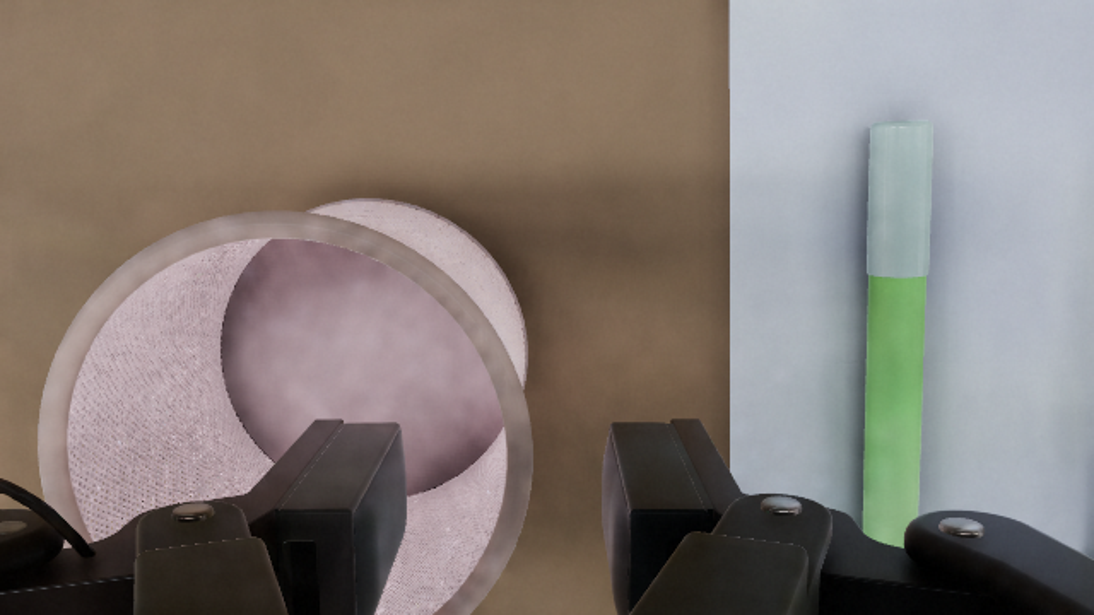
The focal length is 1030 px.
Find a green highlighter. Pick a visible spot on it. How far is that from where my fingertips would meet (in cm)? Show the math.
Where the fingertips would meet: at (507, 472), depth ≈ 17.8 cm
Green highlighter: at (903, 381), depth ≈ 26.4 cm
Forward = object depth - fingertip depth = 26.4 - 17.8 = 8.6 cm
Right of the fingertips ≈ 9.8 cm
Down from the fingertips ≈ -1.0 cm
Distance = √(forward² + right² + down²) = √(8.6² + 9.8² + (-1.0)²) = 13.1 cm
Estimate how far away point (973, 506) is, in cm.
28.4
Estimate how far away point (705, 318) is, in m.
0.28
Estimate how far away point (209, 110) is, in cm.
27.0
